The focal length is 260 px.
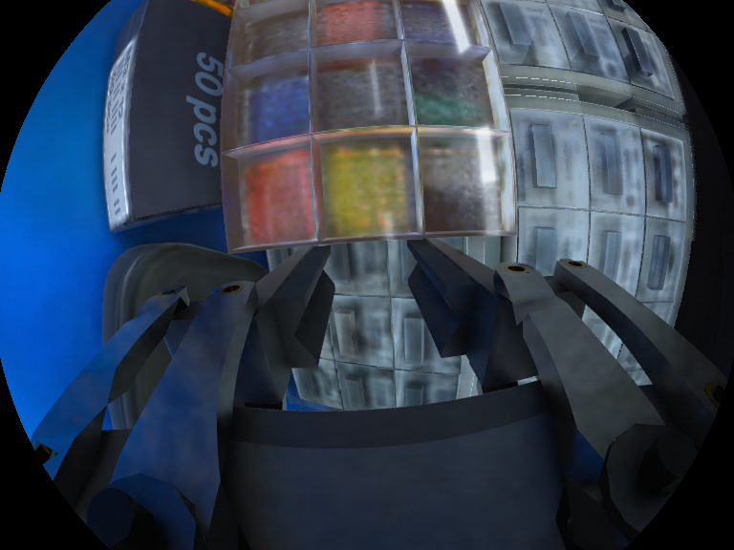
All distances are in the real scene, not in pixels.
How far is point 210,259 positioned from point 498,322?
0.375 feet

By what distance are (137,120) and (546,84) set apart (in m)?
0.22

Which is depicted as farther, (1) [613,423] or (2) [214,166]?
(2) [214,166]

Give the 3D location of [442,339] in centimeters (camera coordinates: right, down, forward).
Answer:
(2.0, 1.8, 6.7)

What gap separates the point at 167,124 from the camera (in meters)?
0.09

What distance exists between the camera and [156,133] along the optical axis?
80 mm

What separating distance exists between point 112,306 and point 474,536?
5.51 inches

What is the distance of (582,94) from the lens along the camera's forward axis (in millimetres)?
103

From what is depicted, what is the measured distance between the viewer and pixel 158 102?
7.6 centimetres

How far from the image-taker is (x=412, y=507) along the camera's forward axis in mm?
14

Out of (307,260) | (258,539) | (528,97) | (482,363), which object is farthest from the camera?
(528,97)

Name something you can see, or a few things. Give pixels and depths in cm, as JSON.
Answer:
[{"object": "clear compartment box", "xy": [292, 134], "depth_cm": 9.5}]

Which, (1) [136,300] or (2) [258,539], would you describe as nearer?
(2) [258,539]

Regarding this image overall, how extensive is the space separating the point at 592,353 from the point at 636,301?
25mm

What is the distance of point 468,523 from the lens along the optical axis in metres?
0.01

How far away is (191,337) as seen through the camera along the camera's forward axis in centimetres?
3.1

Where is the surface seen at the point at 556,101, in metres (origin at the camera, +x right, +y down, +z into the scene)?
(0.117, -0.107, 0.104)

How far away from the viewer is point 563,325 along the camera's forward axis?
0.03 m
